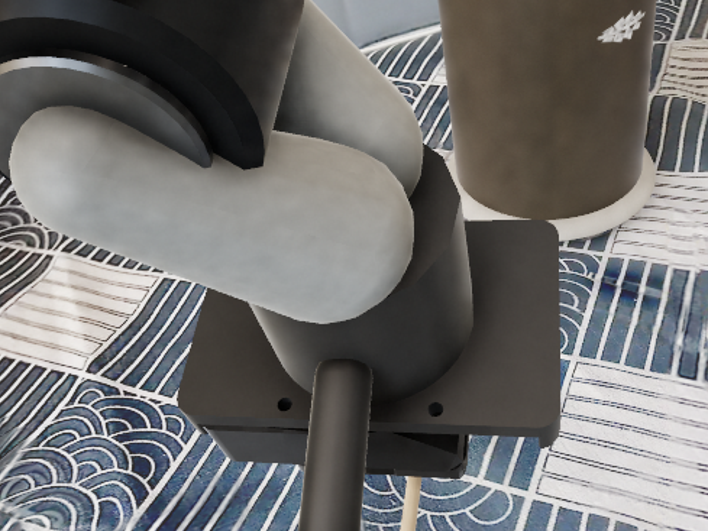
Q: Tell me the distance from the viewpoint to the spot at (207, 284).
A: The depth of the spot at (207, 284) is 160 millimetres.
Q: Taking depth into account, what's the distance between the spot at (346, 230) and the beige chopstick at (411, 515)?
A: The distance separating the spot at (346, 230) and the beige chopstick at (411, 515) is roughly 160 millimetres.
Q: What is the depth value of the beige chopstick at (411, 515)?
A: The camera is separated from the beige chopstick at (411, 515) by 290 millimetres.
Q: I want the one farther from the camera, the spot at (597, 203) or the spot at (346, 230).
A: Depth comparison of the spot at (597, 203) and the spot at (346, 230): the farther is the spot at (597, 203).
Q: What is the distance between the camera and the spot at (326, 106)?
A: The camera's distance to the spot at (326, 106) comes out to 176 millimetres.
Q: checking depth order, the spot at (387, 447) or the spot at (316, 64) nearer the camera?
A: Comparing how far the spot at (387, 447) and the spot at (316, 64) are from the camera, the nearer is the spot at (316, 64).
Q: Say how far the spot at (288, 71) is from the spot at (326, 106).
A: The spot at (326, 106) lies at a distance from the spot at (288, 71) of about 11 millimetres.
